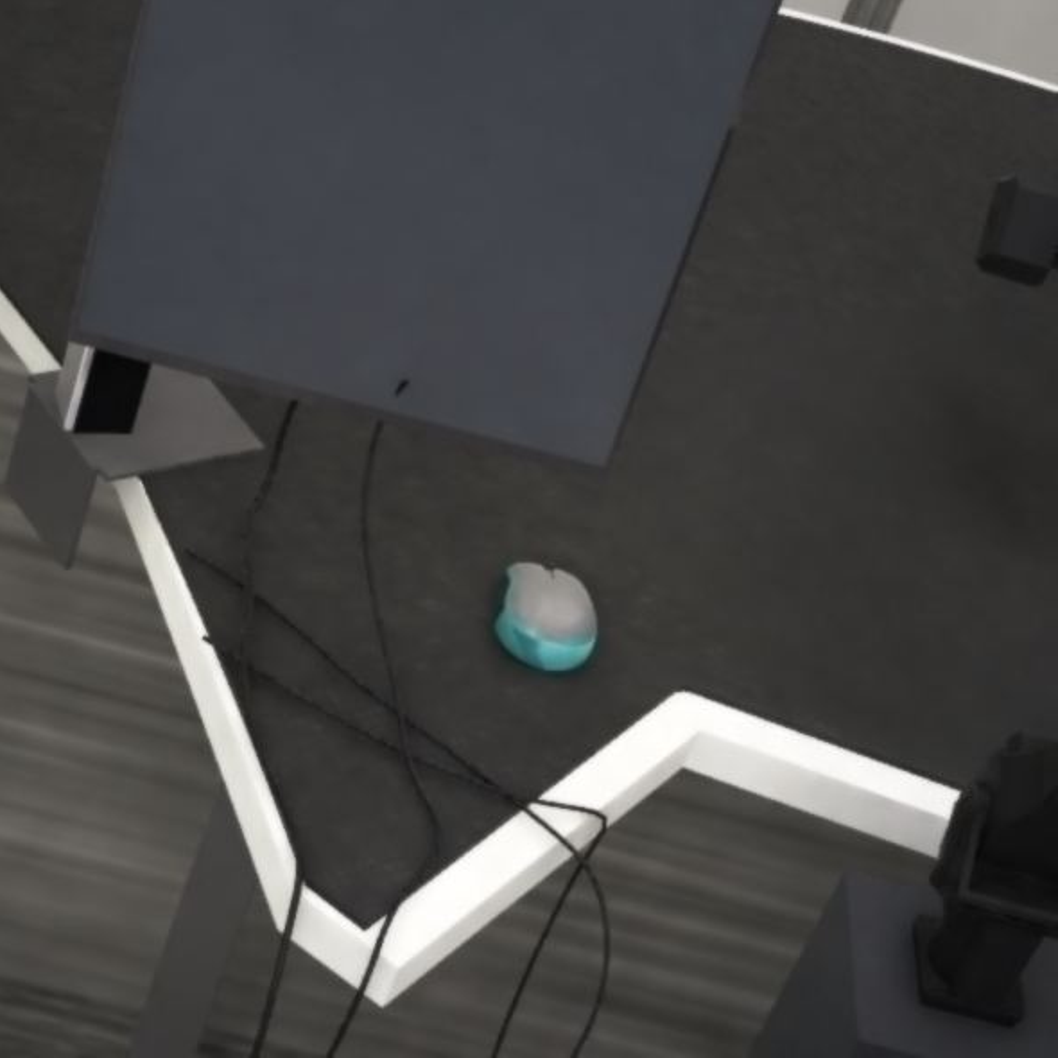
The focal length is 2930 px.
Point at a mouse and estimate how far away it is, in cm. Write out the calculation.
Location: (535, 635)
Edge pixels: (495, 608), (597, 625)
Apparent span = sqrt((597 - 495)**2 + (625 - 608)**2) = 103 px
Real span ~ 6.6 cm
Distance = focal length * real span / apparent span = 2930 * 6.6 / 103 = 187.7 cm
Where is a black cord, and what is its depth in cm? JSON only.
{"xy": [250, 723], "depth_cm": 175.7}
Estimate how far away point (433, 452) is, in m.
2.037
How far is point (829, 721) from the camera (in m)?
1.920
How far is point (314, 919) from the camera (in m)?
1.674
